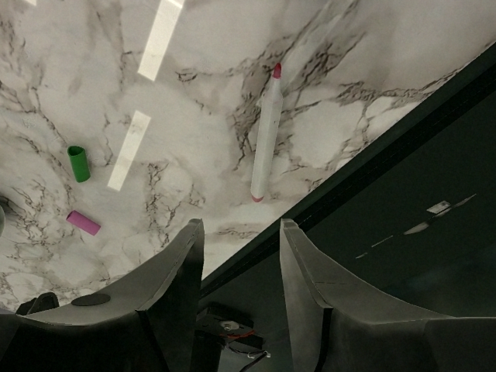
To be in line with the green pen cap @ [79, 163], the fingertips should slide 130 mm left.
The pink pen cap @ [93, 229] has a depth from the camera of 321 mm.
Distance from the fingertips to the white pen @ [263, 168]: 90 mm.
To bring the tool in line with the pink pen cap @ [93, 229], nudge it left.
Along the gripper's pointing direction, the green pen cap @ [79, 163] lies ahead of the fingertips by 90 mm.
